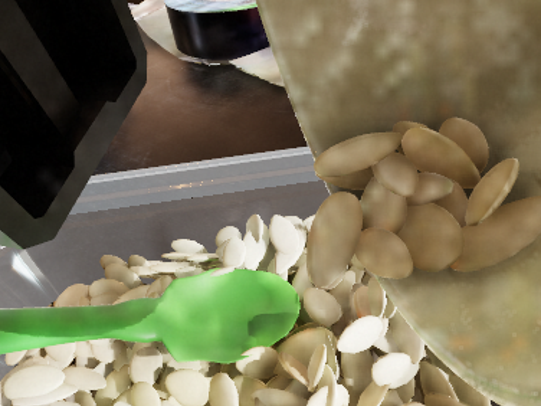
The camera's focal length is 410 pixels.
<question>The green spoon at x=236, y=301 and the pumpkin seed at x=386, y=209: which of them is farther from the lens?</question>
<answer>The green spoon</answer>
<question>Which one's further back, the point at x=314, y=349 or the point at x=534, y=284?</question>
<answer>The point at x=314, y=349</answer>
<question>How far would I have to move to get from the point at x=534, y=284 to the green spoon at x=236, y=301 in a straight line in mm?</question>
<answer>102 millimeters</answer>
